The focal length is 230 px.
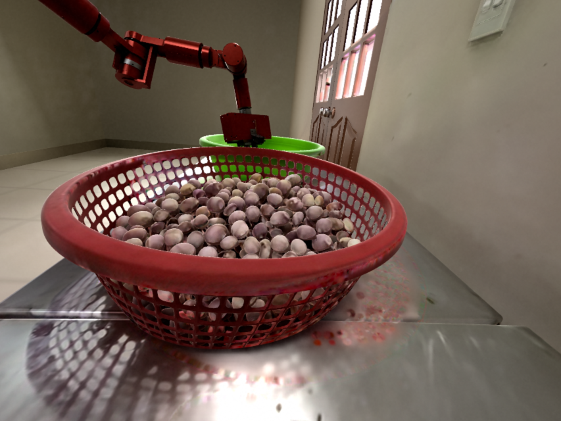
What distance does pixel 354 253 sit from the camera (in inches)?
6.28

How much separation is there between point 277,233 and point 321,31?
7.013 feet

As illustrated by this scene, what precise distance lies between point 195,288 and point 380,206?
24.7 cm

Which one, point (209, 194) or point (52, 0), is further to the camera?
point (52, 0)

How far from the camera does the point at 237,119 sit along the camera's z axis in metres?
0.644

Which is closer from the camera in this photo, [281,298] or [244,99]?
[281,298]

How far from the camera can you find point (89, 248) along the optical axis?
0.139m

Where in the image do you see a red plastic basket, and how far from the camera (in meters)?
[342,265], 0.148 meters

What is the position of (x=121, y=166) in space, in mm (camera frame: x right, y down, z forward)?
(-220, -61, 318)

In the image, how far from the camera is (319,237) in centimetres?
28.3

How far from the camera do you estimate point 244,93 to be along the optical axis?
66.4 cm

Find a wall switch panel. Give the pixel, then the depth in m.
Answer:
(491, 23), 0.397 m

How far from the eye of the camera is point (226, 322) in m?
0.174

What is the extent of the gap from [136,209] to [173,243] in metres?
0.107

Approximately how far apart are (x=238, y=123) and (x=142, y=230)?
47.1 cm

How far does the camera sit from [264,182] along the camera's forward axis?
400 mm

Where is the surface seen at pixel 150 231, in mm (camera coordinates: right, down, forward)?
(-168, 27, 298)

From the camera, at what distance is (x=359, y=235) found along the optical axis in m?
0.328

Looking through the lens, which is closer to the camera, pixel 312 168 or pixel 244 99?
pixel 312 168
